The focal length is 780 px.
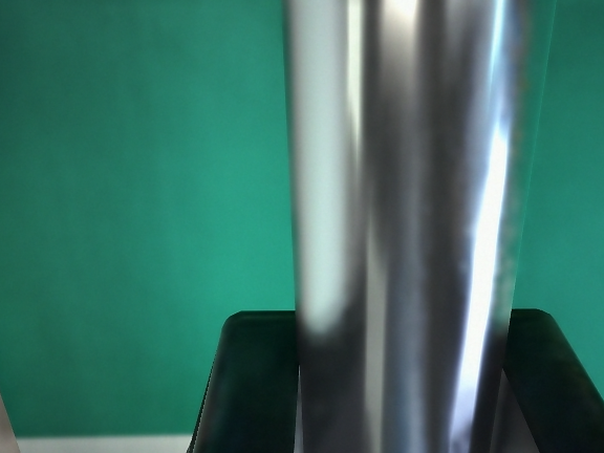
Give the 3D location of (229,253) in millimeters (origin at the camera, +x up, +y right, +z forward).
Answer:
(-5, -14, 148)

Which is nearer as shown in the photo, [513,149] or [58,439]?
[513,149]

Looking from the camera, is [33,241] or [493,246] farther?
[33,241]

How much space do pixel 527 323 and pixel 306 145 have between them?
0.029 m

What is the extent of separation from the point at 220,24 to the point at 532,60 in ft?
0.292

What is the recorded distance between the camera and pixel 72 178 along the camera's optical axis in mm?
140

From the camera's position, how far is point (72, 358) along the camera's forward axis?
0.163m

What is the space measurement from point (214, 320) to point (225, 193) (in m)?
0.030

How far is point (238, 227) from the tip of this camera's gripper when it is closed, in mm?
76

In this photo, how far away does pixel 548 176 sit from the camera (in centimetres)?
13.8

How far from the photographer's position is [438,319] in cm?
4.9

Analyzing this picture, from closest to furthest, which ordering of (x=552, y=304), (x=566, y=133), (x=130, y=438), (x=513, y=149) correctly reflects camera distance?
1. (x=513, y=149)
2. (x=566, y=133)
3. (x=552, y=304)
4. (x=130, y=438)

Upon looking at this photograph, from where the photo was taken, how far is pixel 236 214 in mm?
143

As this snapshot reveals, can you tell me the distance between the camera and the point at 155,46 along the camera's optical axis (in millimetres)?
126

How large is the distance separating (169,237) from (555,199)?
0.071m

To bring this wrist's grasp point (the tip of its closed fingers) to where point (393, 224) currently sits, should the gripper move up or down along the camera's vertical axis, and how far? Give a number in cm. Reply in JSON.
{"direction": "up", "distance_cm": 1.6}

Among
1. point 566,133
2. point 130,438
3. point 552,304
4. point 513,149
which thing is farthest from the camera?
point 130,438

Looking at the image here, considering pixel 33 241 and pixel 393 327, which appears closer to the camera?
pixel 393 327

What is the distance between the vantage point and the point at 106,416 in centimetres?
17.2

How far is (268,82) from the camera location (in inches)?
5.08

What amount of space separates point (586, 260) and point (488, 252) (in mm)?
109

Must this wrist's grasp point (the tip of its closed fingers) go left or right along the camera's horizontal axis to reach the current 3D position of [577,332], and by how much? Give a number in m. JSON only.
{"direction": "right", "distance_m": 0.048}

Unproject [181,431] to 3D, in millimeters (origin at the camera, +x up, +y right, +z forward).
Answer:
(-45, -26, 174)

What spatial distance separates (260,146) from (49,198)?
40 millimetres

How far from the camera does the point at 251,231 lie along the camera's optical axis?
0.476ft

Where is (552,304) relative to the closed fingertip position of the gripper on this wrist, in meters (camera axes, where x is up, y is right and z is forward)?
(0.001, 0.041, 0.080)

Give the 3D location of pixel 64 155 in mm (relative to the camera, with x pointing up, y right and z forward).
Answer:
(12, -41, 137)
